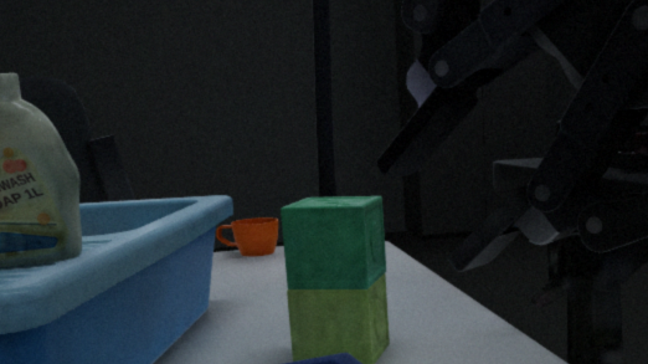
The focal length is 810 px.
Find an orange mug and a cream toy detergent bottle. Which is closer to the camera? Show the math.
Orange mug: at (251, 244), depth ~ 94.5 cm
Cream toy detergent bottle: at (18, 136), depth ~ 39.3 cm
Comparison: 39.3 < 94.5
Closer to the camera: cream toy detergent bottle
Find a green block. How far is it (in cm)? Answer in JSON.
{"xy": [344, 239], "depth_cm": 51.5}
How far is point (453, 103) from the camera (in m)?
0.27
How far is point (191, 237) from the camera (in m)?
0.57
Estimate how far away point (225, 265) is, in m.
0.91
